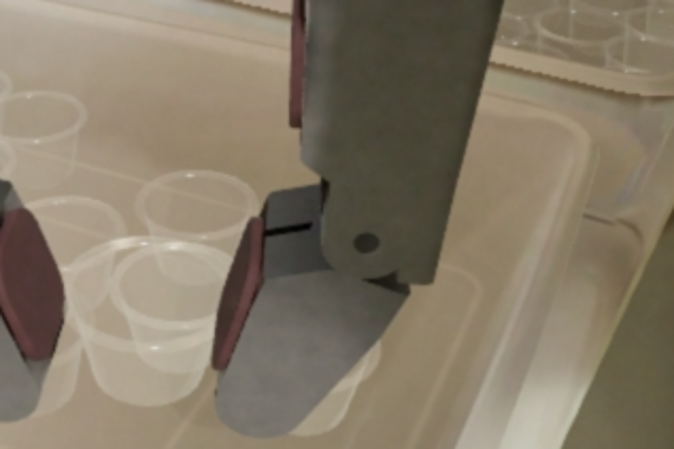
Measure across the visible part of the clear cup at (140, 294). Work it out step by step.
Real span: about 4.5 cm
Edge pixels: (117, 399), (154, 236)
Span in the image = sqrt((154 - 117)^2 + (399 - 236)^2) = 167 px
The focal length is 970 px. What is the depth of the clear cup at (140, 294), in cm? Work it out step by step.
Depth = focal length * real span / span in the image = 970 * 4.5 / 167 = 26.1 cm
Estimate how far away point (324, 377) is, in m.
0.211
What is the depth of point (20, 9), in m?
0.428
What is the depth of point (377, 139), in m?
0.173
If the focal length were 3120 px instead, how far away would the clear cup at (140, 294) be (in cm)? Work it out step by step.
Depth = focal length * real span / span in the image = 3120 * 4.5 / 167 = 84.1 cm
